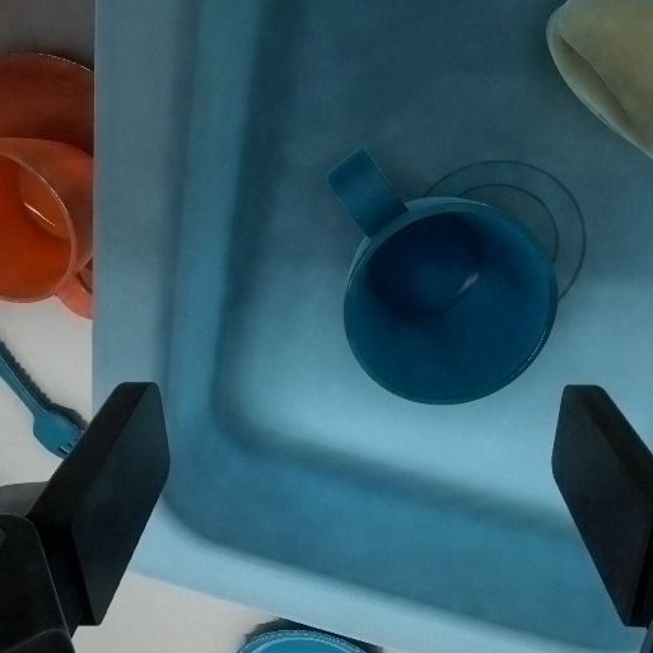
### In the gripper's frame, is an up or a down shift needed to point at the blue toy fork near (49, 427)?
Down.

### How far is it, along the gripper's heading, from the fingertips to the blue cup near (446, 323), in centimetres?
7 centimetres.

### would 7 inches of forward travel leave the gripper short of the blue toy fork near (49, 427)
No.

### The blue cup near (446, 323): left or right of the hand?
Right.

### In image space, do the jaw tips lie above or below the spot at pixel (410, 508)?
Above.

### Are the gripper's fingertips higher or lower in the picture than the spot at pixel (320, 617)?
Higher.

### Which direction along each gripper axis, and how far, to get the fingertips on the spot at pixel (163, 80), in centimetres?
Left by 4 centimetres, up by 6 centimetres, forward by 2 centimetres.

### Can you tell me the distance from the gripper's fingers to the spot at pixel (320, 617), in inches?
4 inches.

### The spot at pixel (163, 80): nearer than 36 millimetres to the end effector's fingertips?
No.

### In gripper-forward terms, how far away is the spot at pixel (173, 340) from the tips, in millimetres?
35 millimetres.

